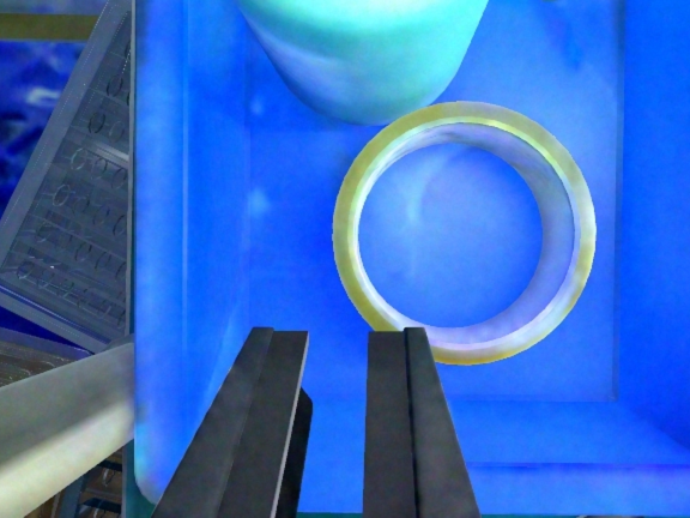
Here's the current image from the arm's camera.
Of the spot at (x=439, y=14) and the yellow tape roll at (x=548, y=294), the one nearer the lens is the spot at (x=439, y=14).
Looking at the spot at (x=376, y=354) and the spot at (x=358, y=457), what sits nearer the lens is the spot at (x=376, y=354).
From where the picture was taken, the spot at (x=648, y=182) is about 21.5cm away.
The spot at (x=222, y=302) has a depth from the camera of 21.8cm.
Looking through the camera, the spot at (x=507, y=112) is about 20.1cm away.
The spot at (x=143, y=227) appears at a camera distance of 18.1cm.
